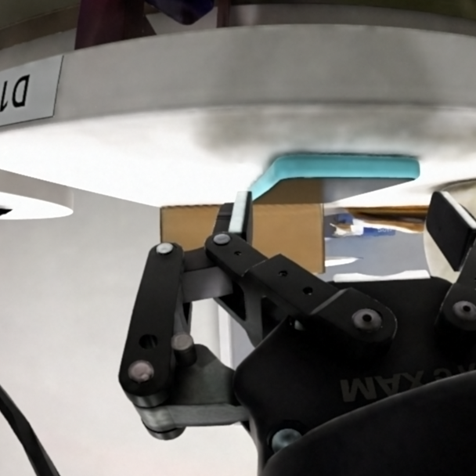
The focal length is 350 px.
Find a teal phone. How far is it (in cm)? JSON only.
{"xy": [355, 178], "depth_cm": 14.7}
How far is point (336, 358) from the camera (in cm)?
7.2
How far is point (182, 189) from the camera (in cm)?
24.9
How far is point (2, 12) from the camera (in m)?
0.859
